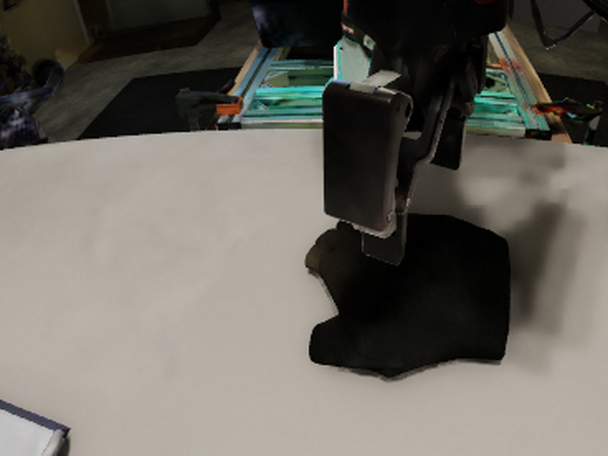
So how far away from us is the black glove seen at column 399, row 323 in this picture (centimeters)?
27.4 centimetres
Determine whether point column 306, row 161 is positioned farther from the camera than point column 222, row 326. Write 1 for yes and 0 for no.
1
How far from the camera would you say point column 536, row 380 is (centimeters)?
25.4 centimetres
Could you estimate how far point column 309, row 9 is from the camera (centimeters)?
85.4 centimetres
What's the difference between how far point column 91, row 332 is and how far point column 380, row 453 is from the camera (centimeters)?
8.7 centimetres
What distance is point column 438, row 19 from the camera at (centimeters)?
16.2 centimetres
